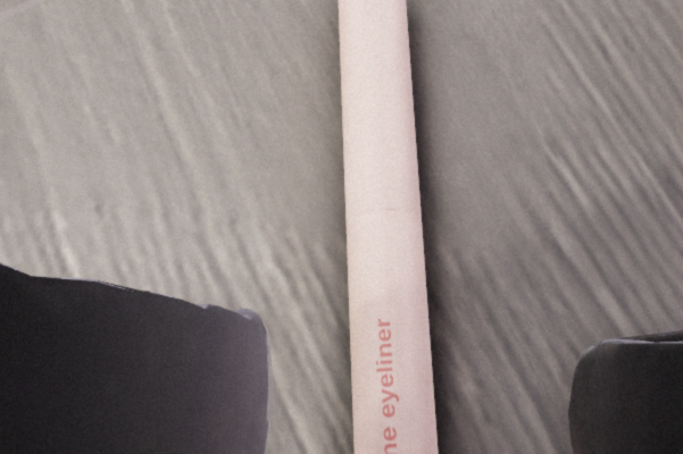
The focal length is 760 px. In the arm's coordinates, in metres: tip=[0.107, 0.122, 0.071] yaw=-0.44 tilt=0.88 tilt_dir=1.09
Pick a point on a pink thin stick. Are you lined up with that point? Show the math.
Pink thin stick: pixel (393, 280)
Going straight down, the gripper lands at: (395, 359)
Offset right in the picture ≈ 0.000 m
Offset up in the picture ≈ 0.012 m
Picture right, in the arm's axes = (cos(yaw), sin(yaw)) = (cos(-0.44), sin(-0.44)) = (0.905, -0.426)
Picture up, in the arm's axes = (-sin(yaw), cos(yaw)) = (0.426, 0.905)
Move = offset right × picture right + offset up × picture up = 0.000 × (0.905, -0.426) + 0.012 × (0.426, 0.905) = (0.005, 0.011) m
Target = tip + move = (0.107, 0.122) + (0.005, 0.011) = (0.112, 0.133) m
Length of the move = √(0.005² + 0.011²) = 0.012 m
Lined up (within 0.02 m)? 0.012 < 0.02, so yes
